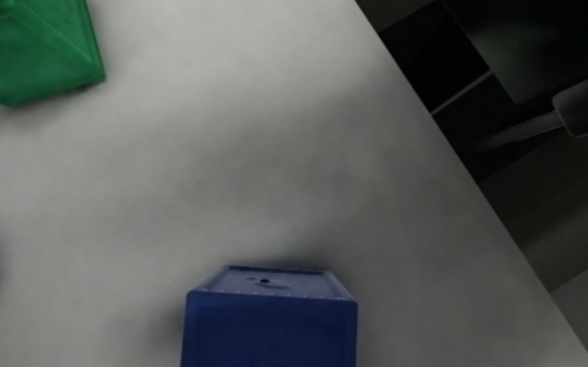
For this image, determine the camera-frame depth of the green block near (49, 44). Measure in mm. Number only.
120
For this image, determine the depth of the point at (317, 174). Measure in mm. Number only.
149
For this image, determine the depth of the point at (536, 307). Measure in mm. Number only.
145
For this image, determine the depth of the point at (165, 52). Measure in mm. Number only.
154
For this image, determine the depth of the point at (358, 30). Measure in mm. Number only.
160
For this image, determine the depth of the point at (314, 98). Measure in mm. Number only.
154
